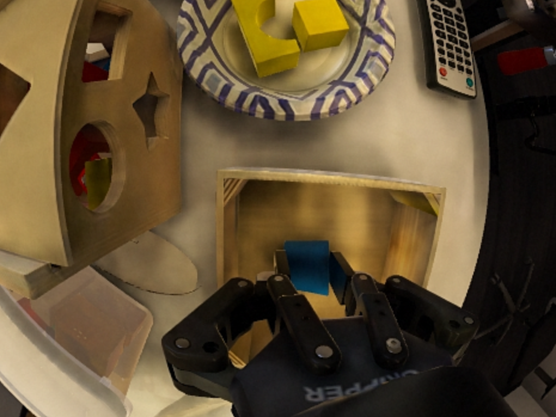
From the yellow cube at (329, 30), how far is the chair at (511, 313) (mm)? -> 1810 mm
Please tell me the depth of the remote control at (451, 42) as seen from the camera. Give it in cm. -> 13.9 cm
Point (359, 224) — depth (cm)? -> 18.5 cm
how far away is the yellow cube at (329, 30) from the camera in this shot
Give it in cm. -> 13.0 cm
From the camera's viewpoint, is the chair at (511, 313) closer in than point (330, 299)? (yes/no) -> no
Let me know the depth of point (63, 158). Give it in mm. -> 62 mm
